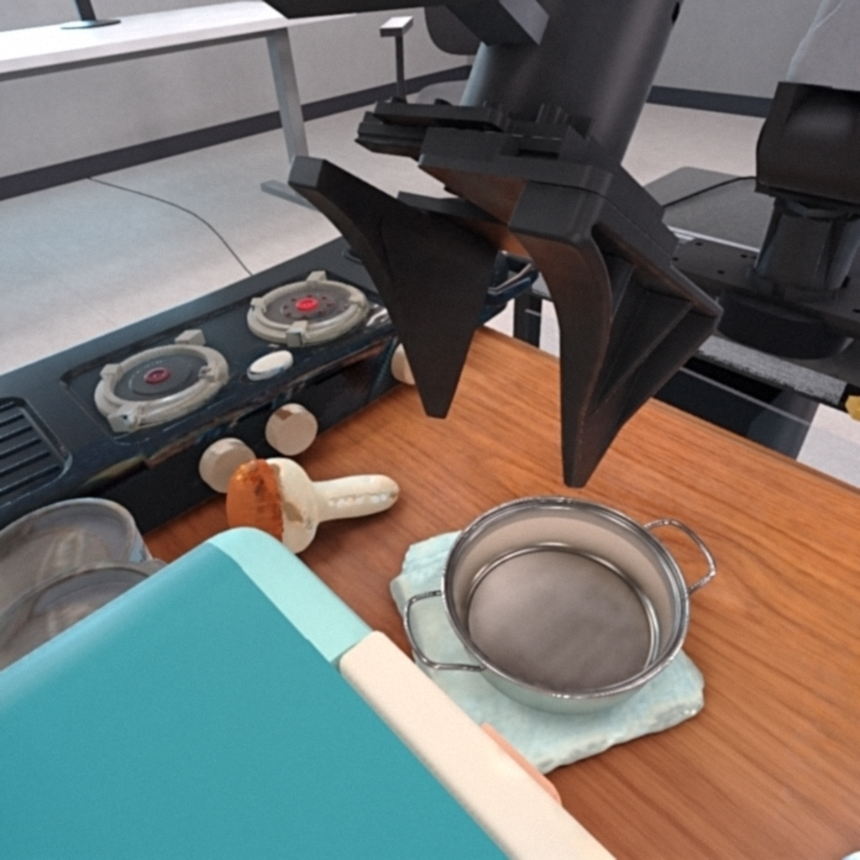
Please report the distance between the lens and the silver pot located at x=531, y=610.
0.281 meters
To grasp the silver pot located at x=531, y=610, what opening width is needed?
0.099 meters
